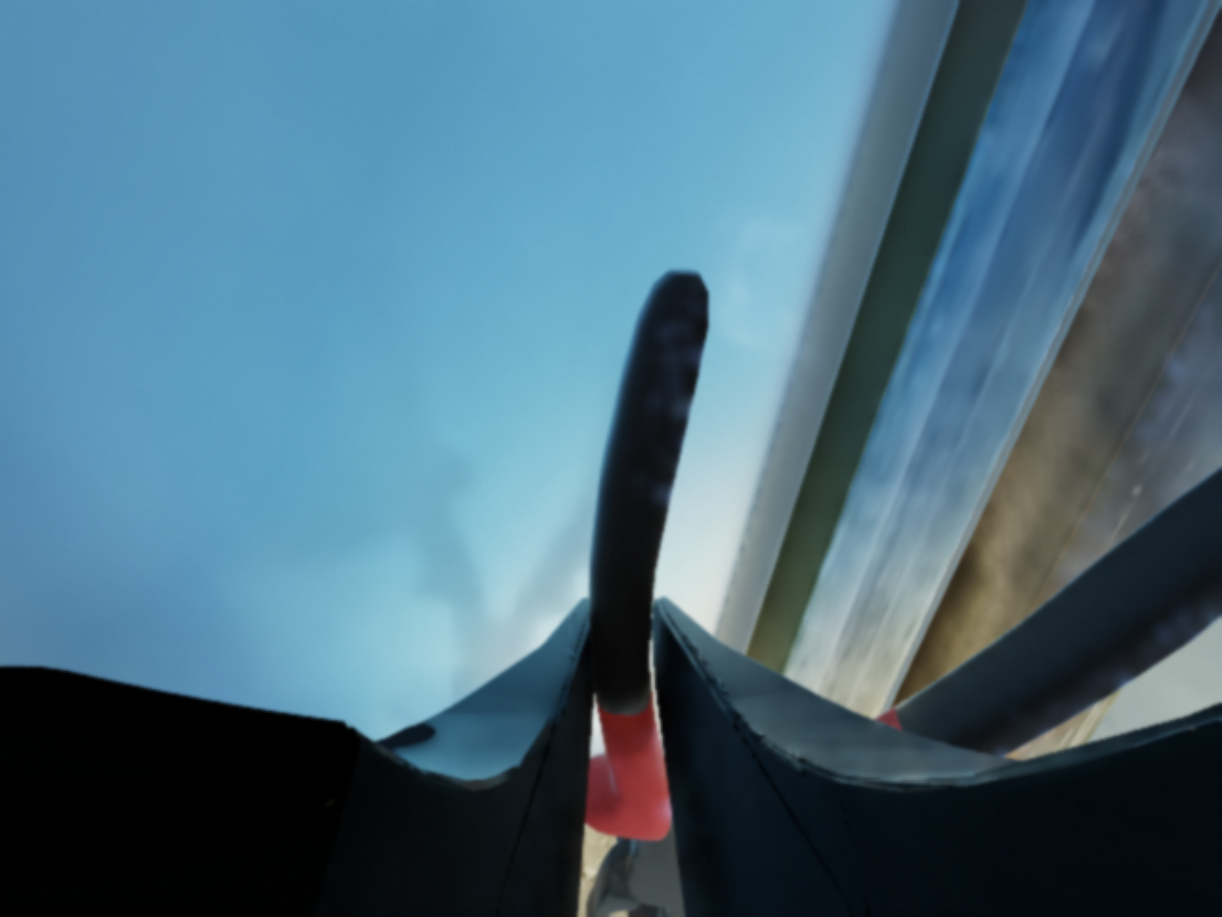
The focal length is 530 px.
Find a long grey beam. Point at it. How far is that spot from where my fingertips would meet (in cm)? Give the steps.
Where the fingertips would meet: pixel (623, 592), depth ~ 11.7 cm
Long grey beam: pixel (898, 518), depth ~ 19.3 cm
Ahead = object depth - fingertip depth = 19.3 - 11.7 = 7.6 cm
Right of the fingertips ~ 10.3 cm
Down from the fingertips ~ -0.7 cm
Straight-line distance = sqrt(ahead**2 + right**2 + down**2) = sqrt(7.6**2 + 10.3**2 + (-0.7)**2) = 12.8 cm
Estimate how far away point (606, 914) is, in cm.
15.6
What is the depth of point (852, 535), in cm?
19.3
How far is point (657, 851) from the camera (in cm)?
13.6
